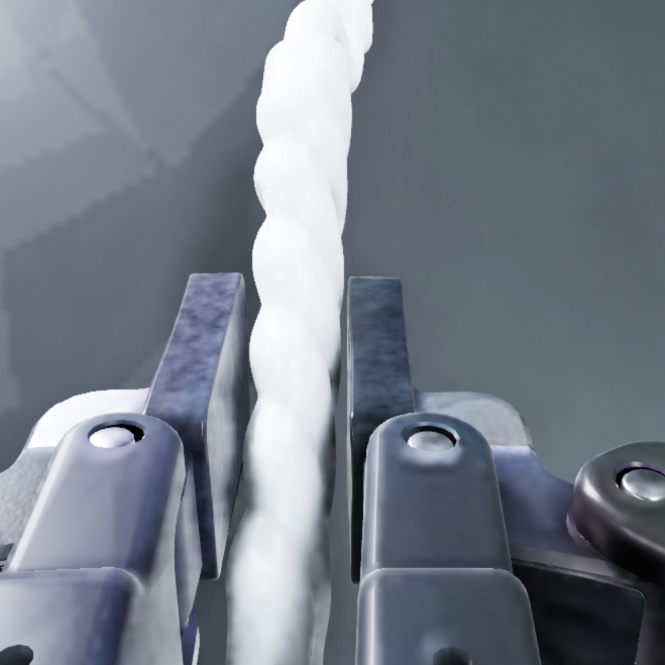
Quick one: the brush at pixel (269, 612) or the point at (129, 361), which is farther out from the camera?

It would be the point at (129, 361).

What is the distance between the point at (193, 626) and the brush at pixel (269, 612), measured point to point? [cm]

~1.2 cm

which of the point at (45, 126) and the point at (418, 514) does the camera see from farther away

The more distant is the point at (45, 126).

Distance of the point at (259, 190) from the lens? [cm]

I'd say 13.0 cm.

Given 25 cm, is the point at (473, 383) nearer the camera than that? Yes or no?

Yes.

